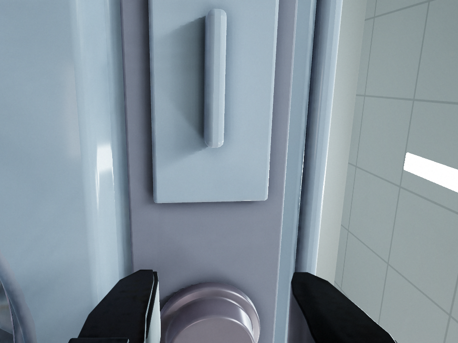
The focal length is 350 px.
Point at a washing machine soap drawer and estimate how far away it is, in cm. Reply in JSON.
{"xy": [191, 137], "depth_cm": 14.3}
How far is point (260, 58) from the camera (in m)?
0.138
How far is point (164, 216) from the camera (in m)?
0.155
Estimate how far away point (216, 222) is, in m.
0.158
